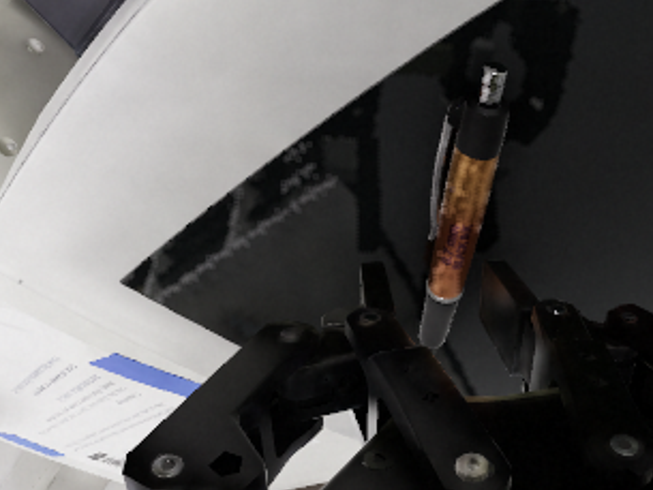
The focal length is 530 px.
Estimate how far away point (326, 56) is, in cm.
11.7
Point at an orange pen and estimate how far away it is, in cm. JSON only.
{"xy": [487, 110], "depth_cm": 11.6}
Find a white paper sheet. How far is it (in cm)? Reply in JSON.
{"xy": [65, 416], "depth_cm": 33.1}
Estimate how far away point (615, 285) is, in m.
0.184
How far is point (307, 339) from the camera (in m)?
0.116
